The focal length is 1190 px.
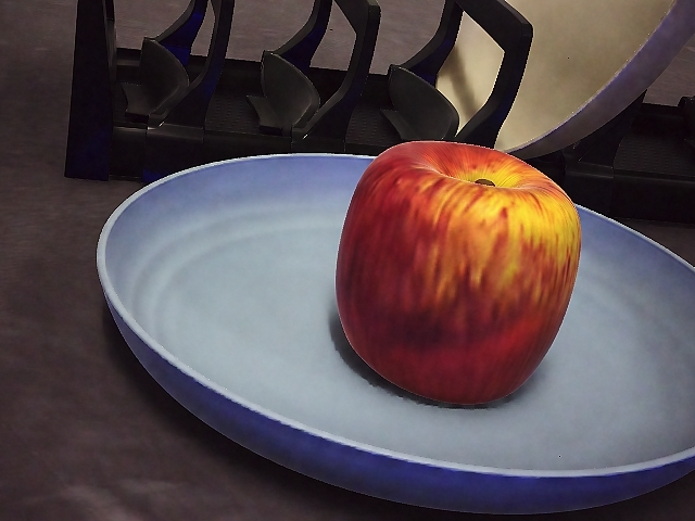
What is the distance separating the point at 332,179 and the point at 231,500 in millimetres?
173

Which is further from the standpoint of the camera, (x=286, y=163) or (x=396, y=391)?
(x=286, y=163)

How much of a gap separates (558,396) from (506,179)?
2.61 inches

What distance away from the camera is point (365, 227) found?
1.055 feet

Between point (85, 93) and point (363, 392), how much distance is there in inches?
6.76

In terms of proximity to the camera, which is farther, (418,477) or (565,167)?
(565,167)

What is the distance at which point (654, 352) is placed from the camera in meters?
0.381

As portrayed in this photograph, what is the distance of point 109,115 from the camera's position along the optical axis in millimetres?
438

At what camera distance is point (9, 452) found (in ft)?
0.956

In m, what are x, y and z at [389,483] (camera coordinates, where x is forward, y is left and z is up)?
(0.273, -0.010, -0.051)

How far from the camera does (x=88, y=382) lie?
32.5 cm

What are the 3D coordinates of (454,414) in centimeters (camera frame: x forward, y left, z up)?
(33.2, -3.0, -4.3)

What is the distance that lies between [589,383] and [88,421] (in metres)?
0.150

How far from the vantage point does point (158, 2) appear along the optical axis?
70.3 centimetres

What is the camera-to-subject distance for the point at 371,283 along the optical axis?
0.321 meters

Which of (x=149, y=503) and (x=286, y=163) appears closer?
(x=149, y=503)

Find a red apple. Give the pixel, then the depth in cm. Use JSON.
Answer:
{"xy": [467, 254], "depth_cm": 30.8}

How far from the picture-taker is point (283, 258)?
405mm
